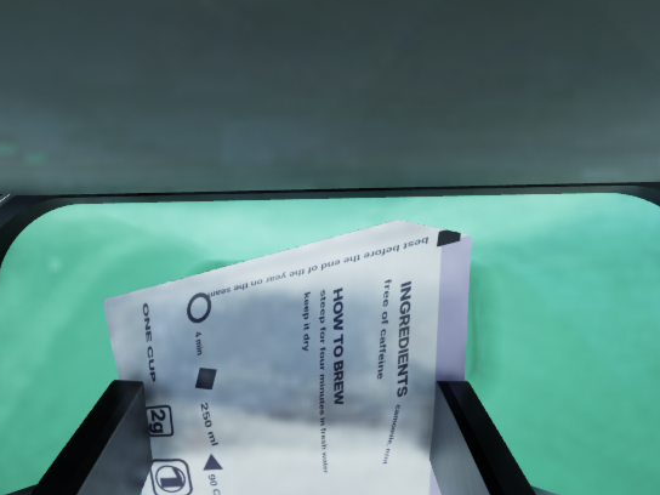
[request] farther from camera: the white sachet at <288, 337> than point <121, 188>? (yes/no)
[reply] no
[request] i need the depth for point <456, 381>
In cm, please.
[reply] 8.7
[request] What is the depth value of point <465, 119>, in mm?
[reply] 67
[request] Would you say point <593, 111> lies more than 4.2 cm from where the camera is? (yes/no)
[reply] yes
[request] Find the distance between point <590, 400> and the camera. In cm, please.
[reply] 17.7
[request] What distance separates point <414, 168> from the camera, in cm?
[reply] 9.7
